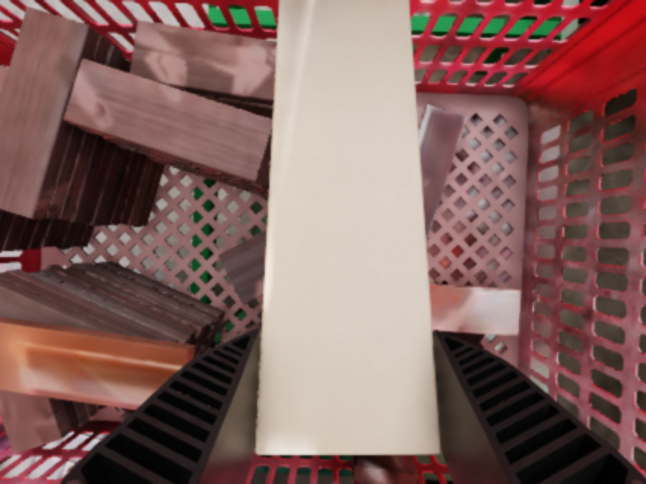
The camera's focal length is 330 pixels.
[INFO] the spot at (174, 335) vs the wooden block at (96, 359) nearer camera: The wooden block at (96, 359).
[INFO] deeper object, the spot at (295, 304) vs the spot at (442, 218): The spot at (442, 218).
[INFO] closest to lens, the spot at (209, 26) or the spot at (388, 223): The spot at (388, 223).
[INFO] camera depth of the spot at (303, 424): 8.5cm.
